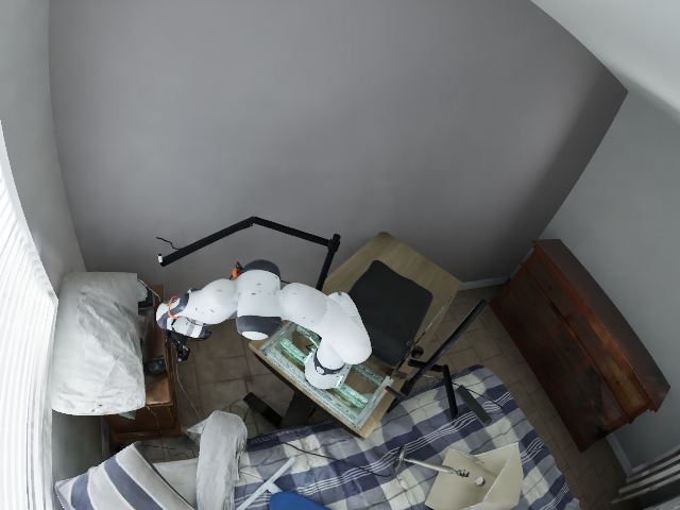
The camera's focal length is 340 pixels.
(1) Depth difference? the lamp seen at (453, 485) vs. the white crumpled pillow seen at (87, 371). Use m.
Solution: 0.230 metres
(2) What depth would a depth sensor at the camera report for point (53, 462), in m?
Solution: 0.733 metres
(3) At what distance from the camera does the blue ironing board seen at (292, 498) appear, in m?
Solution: 0.982 metres
